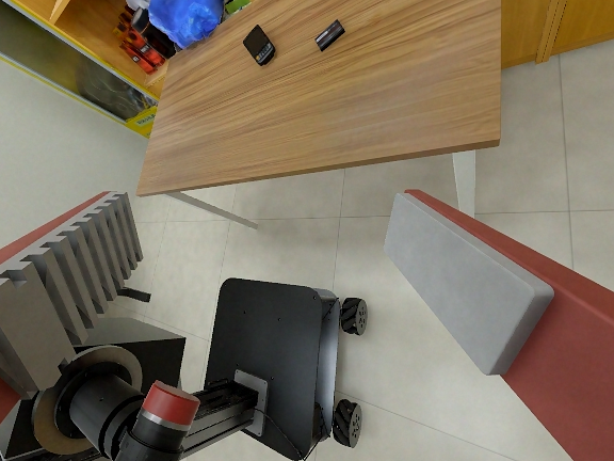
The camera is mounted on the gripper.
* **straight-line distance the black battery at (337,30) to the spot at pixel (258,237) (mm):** 1160
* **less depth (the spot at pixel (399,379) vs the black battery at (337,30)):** black battery at (337,30)
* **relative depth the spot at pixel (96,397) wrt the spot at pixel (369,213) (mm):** -974
